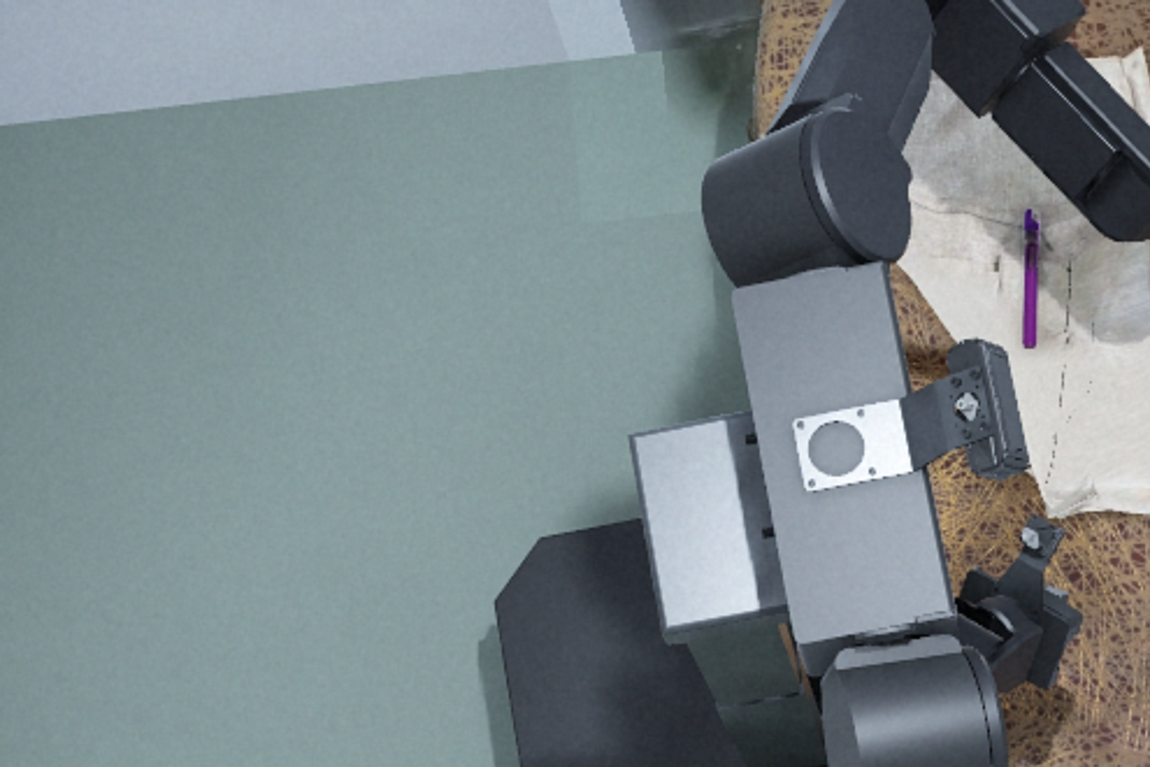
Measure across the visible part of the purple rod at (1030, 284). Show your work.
Actual span ≈ 13.4 cm
Edge pixels: (1029, 348), (1033, 209)
Apparent span = √((1033 - 1029)² + (348 - 209)²) = 139 px
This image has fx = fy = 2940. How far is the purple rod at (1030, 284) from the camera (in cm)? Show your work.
Depth = focal length × actual span / apparent span = 2940 × 13.4 / 139 = 283.4 cm
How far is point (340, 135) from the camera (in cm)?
363.7
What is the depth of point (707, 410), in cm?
351.0
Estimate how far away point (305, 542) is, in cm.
351.5
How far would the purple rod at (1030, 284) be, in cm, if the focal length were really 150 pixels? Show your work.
Depth = focal length × actual span / apparent span = 150 × 13.4 / 139 = 14.5 cm
